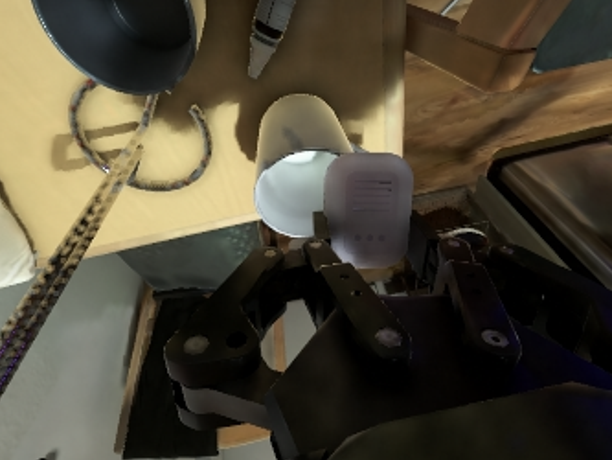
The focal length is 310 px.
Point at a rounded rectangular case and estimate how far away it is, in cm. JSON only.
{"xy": [379, 207], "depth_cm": 15.1}
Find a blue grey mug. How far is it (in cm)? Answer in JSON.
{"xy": [103, 15], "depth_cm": 23.2}
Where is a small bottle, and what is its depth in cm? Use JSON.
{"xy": [280, 4], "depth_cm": 23.4}
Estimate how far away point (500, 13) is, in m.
0.204
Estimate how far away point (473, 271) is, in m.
0.099
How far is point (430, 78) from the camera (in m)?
1.079
